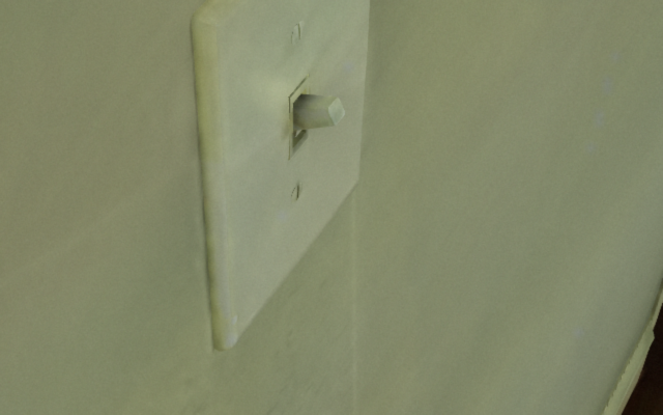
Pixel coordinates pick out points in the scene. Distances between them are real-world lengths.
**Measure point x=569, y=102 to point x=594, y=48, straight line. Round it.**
Approx. 0.03 m

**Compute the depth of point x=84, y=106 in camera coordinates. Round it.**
Approx. 0.27 m

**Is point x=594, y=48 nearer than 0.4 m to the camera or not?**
Nope

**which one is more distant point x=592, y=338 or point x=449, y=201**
Point x=592, y=338

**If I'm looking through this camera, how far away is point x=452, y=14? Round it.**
Approx. 0.47 m

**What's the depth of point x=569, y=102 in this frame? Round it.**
Approx. 0.72 m

